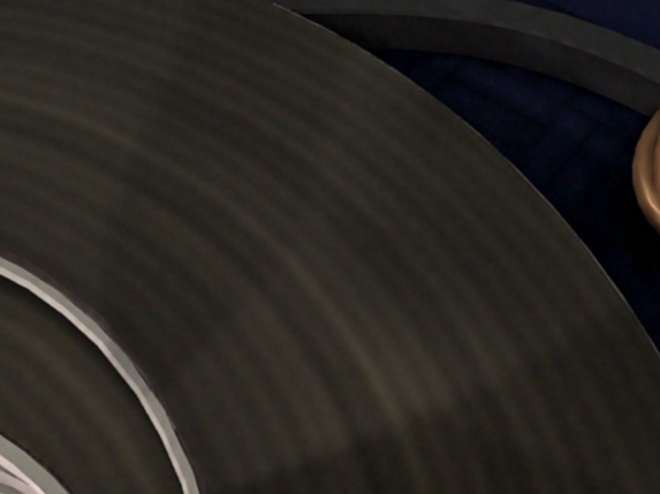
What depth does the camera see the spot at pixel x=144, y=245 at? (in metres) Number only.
0.129
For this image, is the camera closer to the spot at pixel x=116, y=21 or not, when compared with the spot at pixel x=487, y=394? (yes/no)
No.
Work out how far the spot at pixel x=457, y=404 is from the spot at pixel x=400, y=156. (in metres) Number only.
0.037
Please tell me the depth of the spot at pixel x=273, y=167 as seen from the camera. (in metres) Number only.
0.135
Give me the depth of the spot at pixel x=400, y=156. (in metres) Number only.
0.136
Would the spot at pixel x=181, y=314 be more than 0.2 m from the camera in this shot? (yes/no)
No.
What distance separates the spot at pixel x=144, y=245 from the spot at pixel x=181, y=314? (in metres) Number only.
0.012
